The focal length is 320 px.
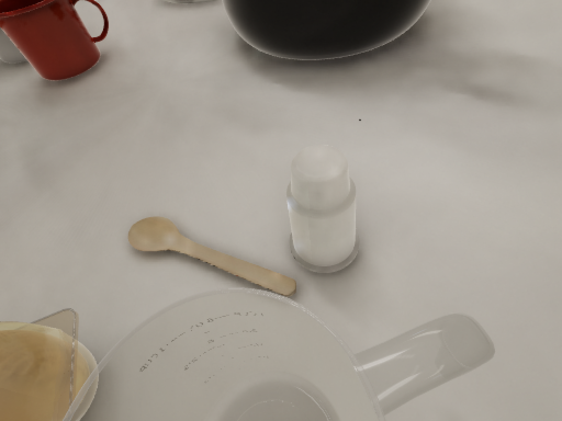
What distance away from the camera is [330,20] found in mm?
287

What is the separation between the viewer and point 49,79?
0.40 m

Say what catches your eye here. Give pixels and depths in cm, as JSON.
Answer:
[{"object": "salt shaker", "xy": [332, 241], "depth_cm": 16.9}, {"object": "wooden spoon", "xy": [154, 228], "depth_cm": 22.5}]

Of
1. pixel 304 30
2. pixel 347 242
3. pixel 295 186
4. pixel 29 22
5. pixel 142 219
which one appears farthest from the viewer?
pixel 29 22

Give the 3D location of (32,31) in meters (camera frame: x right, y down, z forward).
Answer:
(-0.272, -0.197, 0.349)

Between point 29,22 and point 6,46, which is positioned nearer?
point 29,22

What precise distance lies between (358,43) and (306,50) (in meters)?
0.05

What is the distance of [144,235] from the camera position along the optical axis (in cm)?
22.2

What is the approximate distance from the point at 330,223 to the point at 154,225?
5.32 inches

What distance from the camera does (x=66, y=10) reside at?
36.2cm

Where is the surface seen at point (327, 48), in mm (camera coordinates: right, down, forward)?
(46, -159, 313)

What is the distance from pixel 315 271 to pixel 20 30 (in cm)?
41.4

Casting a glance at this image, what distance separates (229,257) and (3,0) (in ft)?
1.43

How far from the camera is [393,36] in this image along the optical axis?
1.062ft

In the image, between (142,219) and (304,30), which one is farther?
(304,30)

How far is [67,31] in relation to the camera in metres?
0.37

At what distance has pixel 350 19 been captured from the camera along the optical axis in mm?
287

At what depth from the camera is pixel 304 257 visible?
7.42 inches
